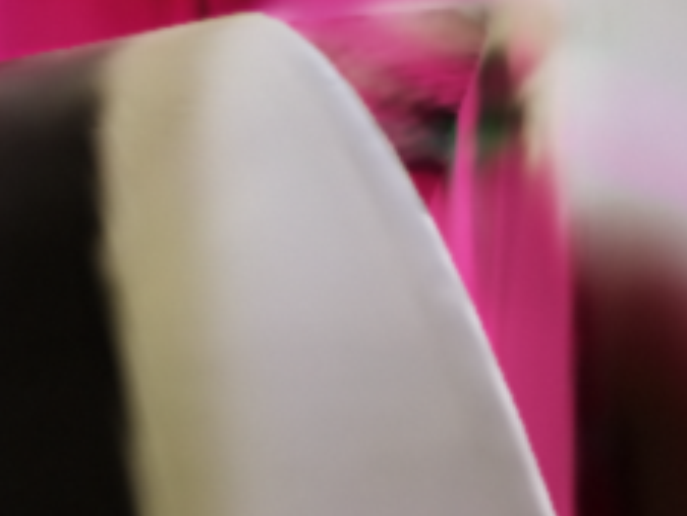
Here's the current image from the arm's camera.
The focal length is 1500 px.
Identify whichever of the spot at pixel x=459, y=105 and the spot at pixel x=581, y=270 lies farther from the camera. Answer in a sentence.
Of the spot at pixel x=459, y=105 and the spot at pixel x=581, y=270, the more remote from the camera is the spot at pixel x=459, y=105.
Need depth of the spot at pixel x=35, y=102 from the camera. (Unit: centimetres) Tell me briefly.
The spot at pixel x=35, y=102 sits 6 cm from the camera.
Work out how far the spot at pixel x=667, y=160 is from the camera's viewpoint. (Unit: centimetres) Answer in a sentence.
The spot at pixel x=667, y=160 is at a depth of 8 cm.
Quick sanity check: the spot at pixel x=261, y=322 more than 2 cm out from the camera? True or false?
true
distance from camera to the spot at pixel x=642, y=123 (centimetres)? Answer in a sentence.
From the viewpoint of this photo, the spot at pixel x=642, y=123 is 8 cm away.
More than 20 cm between the camera and the spot at pixel x=642, y=129? True or false?
false
Q: distance between the spot at pixel x=35, y=102 and the spot at pixel x=642, y=123 (centimetres)? Answer in a sentence.
From the spot at pixel x=35, y=102 to the spot at pixel x=642, y=123 it is 3 cm.
